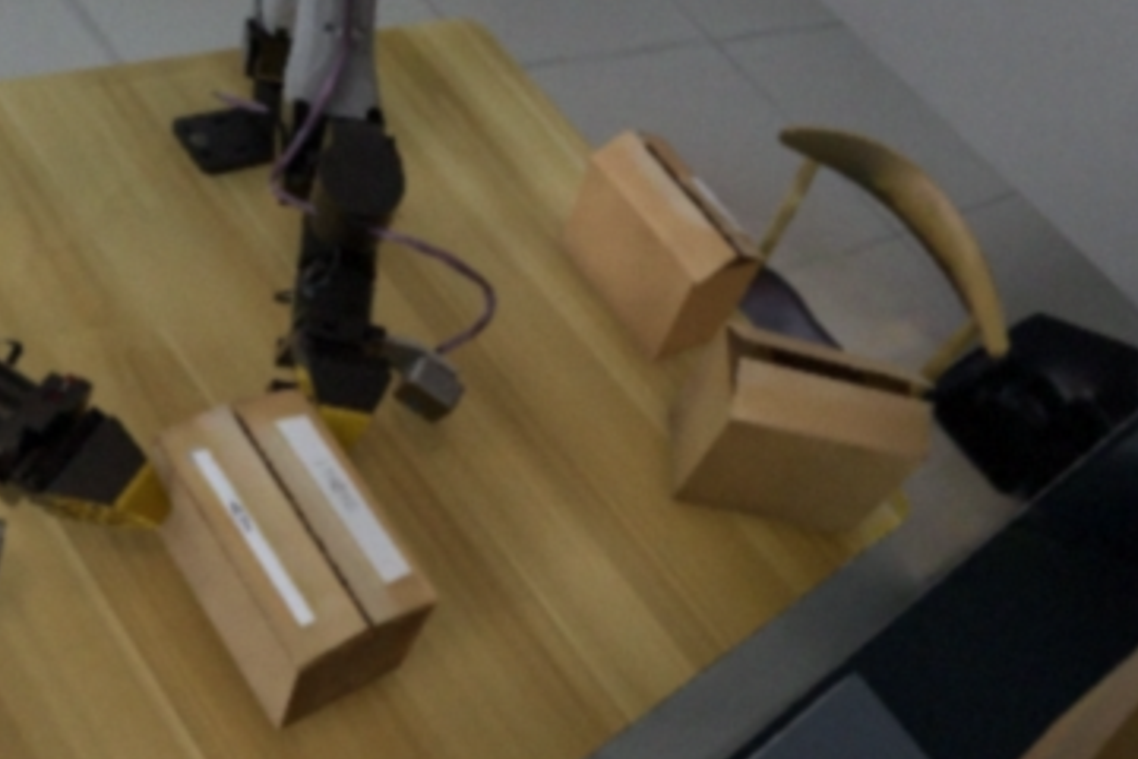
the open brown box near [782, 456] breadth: 241 mm
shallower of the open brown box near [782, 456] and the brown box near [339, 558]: the brown box
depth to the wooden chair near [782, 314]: 1558 mm
